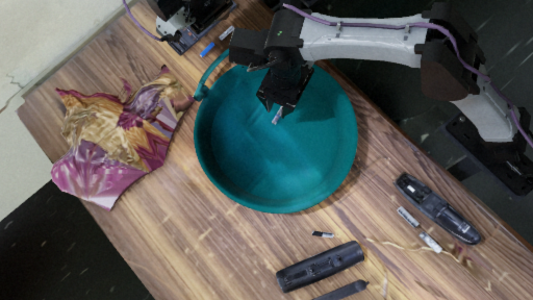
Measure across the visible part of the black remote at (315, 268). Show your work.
Actual size ≈ 18.3 cm
Endpoints: (279, 284), (361, 249)
Size in pixels = √((361 − 279)² + (284 − 249)²) = 89 px
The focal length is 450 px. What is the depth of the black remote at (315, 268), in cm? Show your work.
Distance = focal length × actual size / size in pixels = 450 × 18.3 / 89 = 92.5 cm
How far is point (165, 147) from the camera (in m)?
1.050
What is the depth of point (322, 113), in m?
1.018
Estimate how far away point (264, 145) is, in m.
1.023
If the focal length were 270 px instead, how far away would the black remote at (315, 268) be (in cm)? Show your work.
Distance = focal length × actual size / size in pixels = 270 × 18.3 / 89 = 55.5 cm
